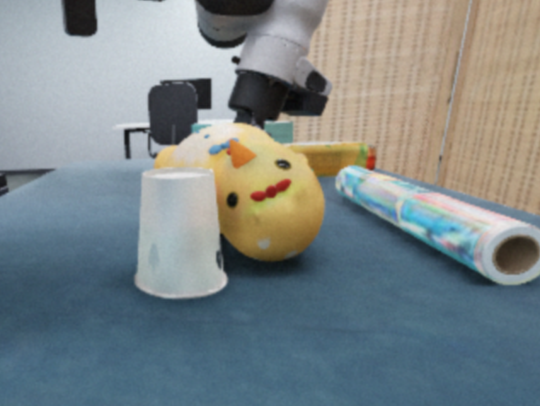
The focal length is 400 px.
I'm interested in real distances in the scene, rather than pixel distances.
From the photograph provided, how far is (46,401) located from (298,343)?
0.454 ft

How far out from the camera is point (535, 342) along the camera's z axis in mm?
269

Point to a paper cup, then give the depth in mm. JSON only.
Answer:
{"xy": [171, 214], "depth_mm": 264}

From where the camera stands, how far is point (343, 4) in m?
1.155

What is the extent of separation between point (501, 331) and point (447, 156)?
1054 millimetres

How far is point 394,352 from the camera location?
0.788 ft

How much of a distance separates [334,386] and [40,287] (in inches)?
8.45

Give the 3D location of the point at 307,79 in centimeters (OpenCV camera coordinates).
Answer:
(3.0, -16.2, 58.3)

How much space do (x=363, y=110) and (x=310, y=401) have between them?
1107 millimetres

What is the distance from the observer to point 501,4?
1103 millimetres

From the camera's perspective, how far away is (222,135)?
1.277 feet

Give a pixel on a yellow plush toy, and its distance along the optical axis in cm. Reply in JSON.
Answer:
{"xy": [254, 210], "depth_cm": 31.2}

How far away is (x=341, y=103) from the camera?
3.975 feet

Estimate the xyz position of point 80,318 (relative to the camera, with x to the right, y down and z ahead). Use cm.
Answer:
(-12.5, 7.6, 23.2)

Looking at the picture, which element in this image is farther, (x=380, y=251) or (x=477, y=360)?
(x=380, y=251)

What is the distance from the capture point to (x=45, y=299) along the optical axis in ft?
0.819

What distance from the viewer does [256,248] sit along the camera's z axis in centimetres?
32.3
